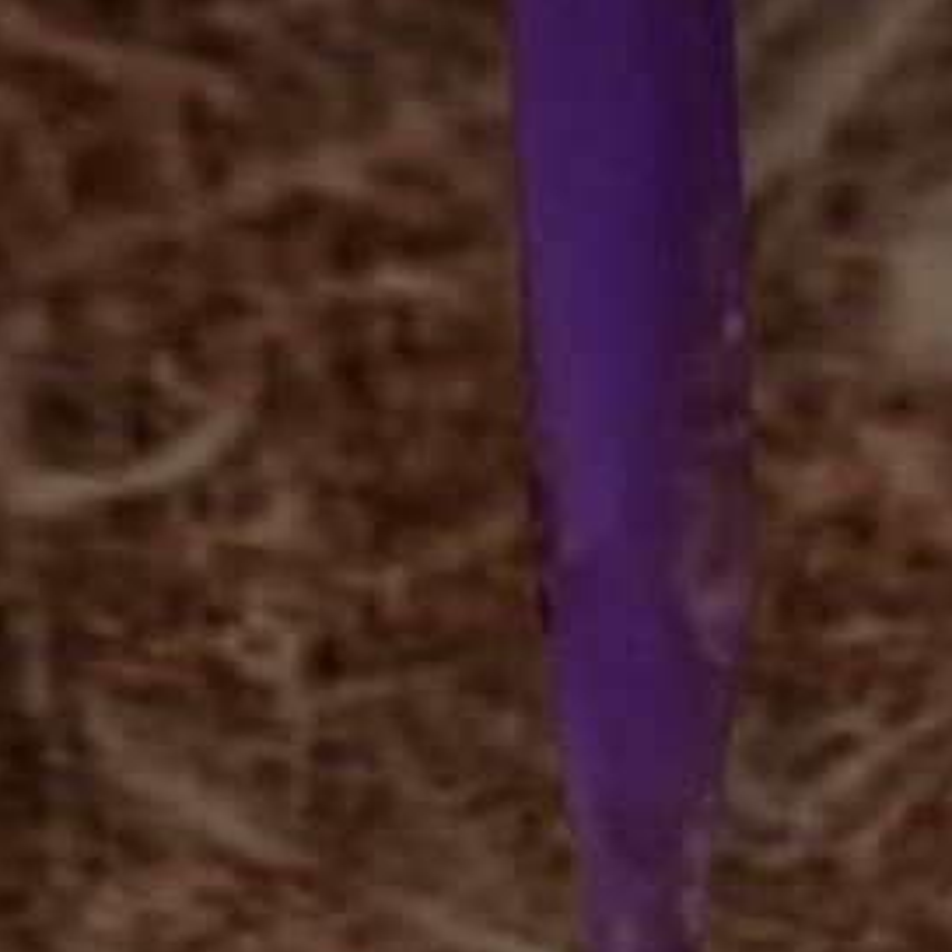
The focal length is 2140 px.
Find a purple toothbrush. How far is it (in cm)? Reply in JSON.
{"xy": [642, 257], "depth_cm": 12.6}
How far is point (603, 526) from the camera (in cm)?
13.7
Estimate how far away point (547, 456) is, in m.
0.136
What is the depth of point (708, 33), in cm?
12.0
